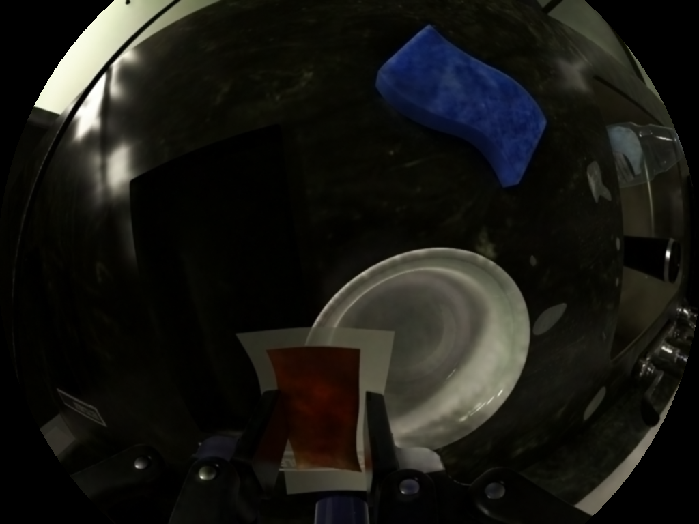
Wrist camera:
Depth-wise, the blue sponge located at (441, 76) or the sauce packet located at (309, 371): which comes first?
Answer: Should be the sauce packet.
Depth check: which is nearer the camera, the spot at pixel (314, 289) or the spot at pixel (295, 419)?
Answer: the spot at pixel (295, 419)
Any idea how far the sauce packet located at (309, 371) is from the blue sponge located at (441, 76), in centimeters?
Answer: That's roughly 17.0 centimetres.
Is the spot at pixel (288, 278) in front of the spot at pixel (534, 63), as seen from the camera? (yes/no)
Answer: No
